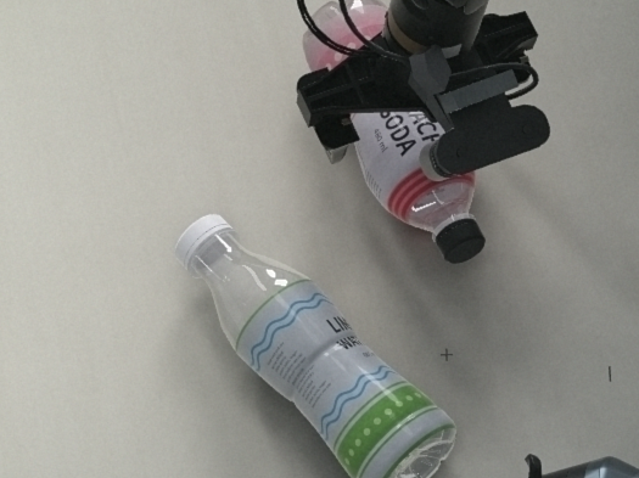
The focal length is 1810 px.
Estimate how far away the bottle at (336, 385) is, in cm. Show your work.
Real size: about 21.4 cm
Opposite edges: (199, 248), (429, 477)
Size in pixels = sqrt((429 - 199)^2 + (477 - 248)^2) = 325 px
Depth = focal length * real size / size in pixels = 1810 * 21.4 / 325 = 119.2 cm
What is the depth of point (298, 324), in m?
1.15
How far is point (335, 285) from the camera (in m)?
1.24
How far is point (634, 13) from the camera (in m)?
1.34
